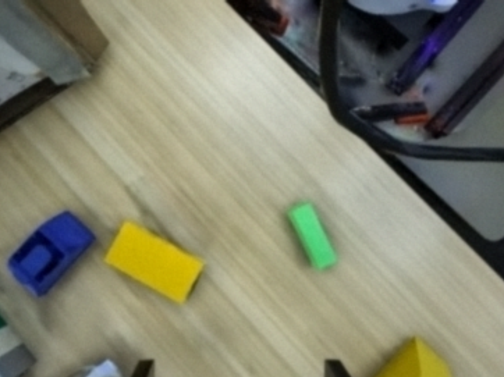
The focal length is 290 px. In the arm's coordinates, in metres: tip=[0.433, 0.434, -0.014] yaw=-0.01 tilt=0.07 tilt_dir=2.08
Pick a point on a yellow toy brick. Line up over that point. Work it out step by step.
Yellow toy brick: pixel (152, 251)
Going straight down, the gripper lands at: (236, 316)
Error right in the image ≈ -0.061 m
Error up in the image ≈ 0.054 m
Image right, in the arm's axes = (cos(yaw), sin(yaw)) = (cos(-0.01), sin(-0.01)) = (1.000, -0.010)
Image up, in the arm's axes = (-sin(yaw), cos(yaw)) = (0.010, 1.000)
Move = error right × image right + error up × image up = -0.061 × (1.000, -0.010) + 0.054 × (0.010, 1.000) = (-0.060, 0.055) m
Target = tip + move = (0.433, 0.434) + (-0.060, 0.055) = (0.373, 0.489) m
Length of the move = √((-0.060)² + 0.055²) = 0.081 m
Lined up before the move (within 0.02 m)? 0.081 ≥ 0.02, so no
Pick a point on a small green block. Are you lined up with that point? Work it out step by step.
Small green block: pixel (311, 244)
Going straight down, the gripper lands at: (236, 316)
Error right in the image ≈ 0.053 m
Error up in the image ≈ 0.059 m
Image right, in the arm's axes = (cos(yaw), sin(yaw)) = (cos(-0.01), sin(-0.01)) = (1.000, -0.010)
Image up, in the arm's axes = (-sin(yaw), cos(yaw)) = (0.010, 1.000)
Move = error right × image right + error up × image up = 0.053 × (1.000, -0.010) + 0.059 × (0.010, 1.000) = (0.054, 0.058) m
Target = tip + move = (0.433, 0.434) + (0.054, 0.058) = (0.487, 0.492) m
Length of the move = √(0.054² + 0.058²) = 0.079 m
Lined up (within 0.02 m)? 0.079 ≥ 0.02, so no
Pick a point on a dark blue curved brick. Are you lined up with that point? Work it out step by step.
Dark blue curved brick: pixel (52, 237)
Going straight down, the gripper lands at: (236, 316)
Error right in the image ≈ -0.135 m
Error up in the image ≈ 0.064 m
Image right, in the arm's axes = (cos(yaw), sin(yaw)) = (cos(-0.01), sin(-0.01)) = (1.000, -0.010)
Image up, in the arm's axes = (-sin(yaw), cos(yaw)) = (0.010, 1.000)
Move = error right × image right + error up × image up = -0.135 × (1.000, -0.010) + 0.064 × (0.010, 1.000) = (-0.134, 0.065) m
Target = tip + move = (0.433, 0.434) + (-0.134, 0.065) = (0.299, 0.499) m
Length of the move = √((-0.134)² + 0.065²) = 0.149 m
Lined up (within 0.02 m)? 0.149 ≥ 0.02, so no
